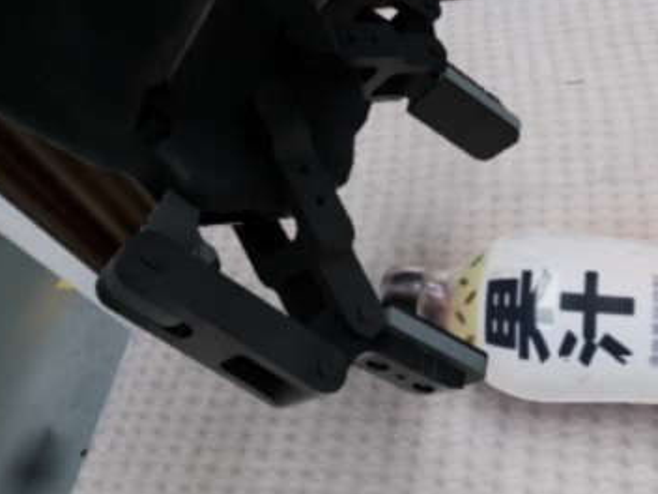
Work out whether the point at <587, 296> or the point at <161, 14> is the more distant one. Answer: The point at <587, 296>
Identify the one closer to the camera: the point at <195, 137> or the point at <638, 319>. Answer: The point at <195, 137>
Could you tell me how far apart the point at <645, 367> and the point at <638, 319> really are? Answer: Around 0.016 meters
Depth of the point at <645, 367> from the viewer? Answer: Around 0.209 meters
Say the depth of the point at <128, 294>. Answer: Around 0.149 meters
